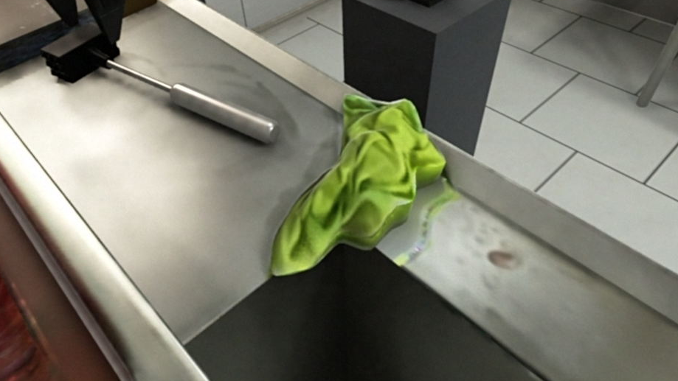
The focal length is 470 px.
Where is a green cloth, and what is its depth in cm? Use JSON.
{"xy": [370, 172], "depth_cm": 30.8}
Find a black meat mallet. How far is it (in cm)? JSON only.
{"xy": [74, 60], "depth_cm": 44.2}
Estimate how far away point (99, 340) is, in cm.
17.5
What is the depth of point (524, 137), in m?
1.652
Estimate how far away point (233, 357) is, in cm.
30.7
